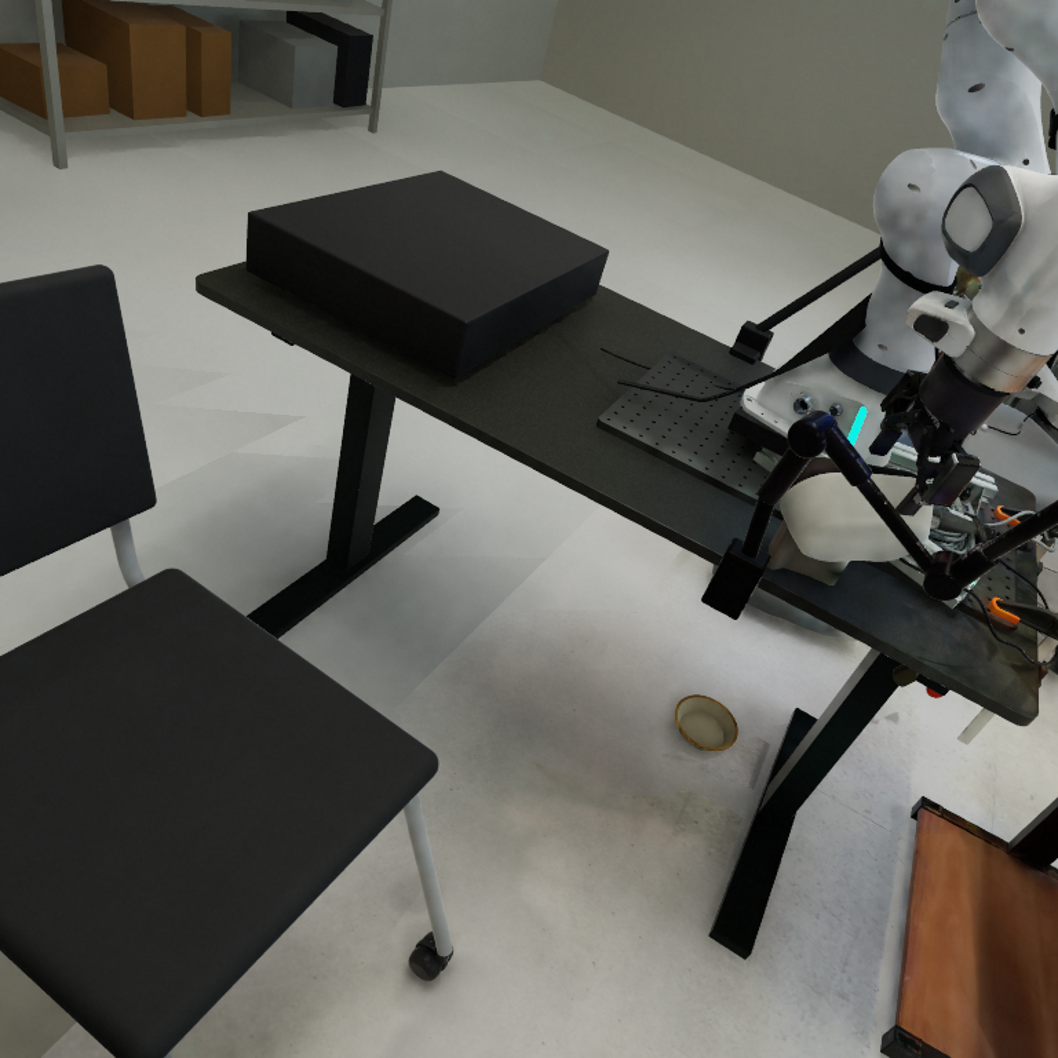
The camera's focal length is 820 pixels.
Hey, how wide's the bowl? [m]

It measures about 0.13 metres.

Of the bowl and the side chair @ x=94, y=832, which one is farther from the camera?

The bowl, it's more distant.

